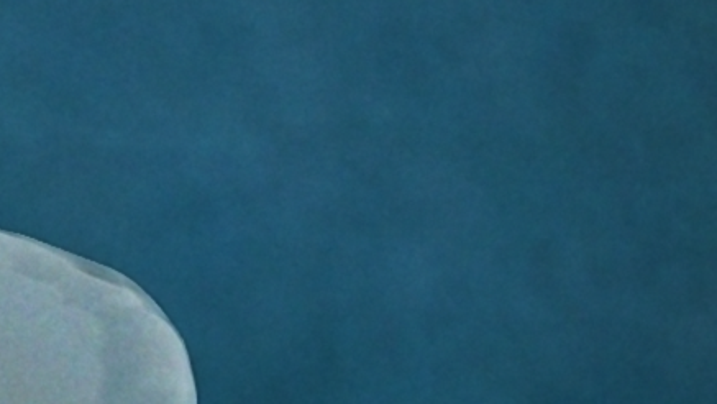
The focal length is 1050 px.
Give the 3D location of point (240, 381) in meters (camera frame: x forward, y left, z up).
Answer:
(0.158, 0.017, -0.027)

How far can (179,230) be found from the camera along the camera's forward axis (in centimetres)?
16.1

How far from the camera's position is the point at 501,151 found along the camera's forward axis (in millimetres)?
182

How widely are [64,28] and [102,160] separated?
0.86 inches

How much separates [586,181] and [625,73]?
0.95 inches

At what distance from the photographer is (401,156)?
0.176 m

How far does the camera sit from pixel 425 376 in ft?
0.549

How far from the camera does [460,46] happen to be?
0.185 m

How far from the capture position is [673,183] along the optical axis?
19.1 centimetres

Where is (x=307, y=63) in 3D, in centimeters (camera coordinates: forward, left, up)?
(17.5, 0.8, 2.3)

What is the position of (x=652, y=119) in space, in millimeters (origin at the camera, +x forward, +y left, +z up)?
(194, -55, 15)

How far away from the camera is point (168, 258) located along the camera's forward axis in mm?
160

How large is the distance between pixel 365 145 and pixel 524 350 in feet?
0.140

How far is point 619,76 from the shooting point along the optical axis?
19.4cm

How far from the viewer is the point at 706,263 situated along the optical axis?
189 mm
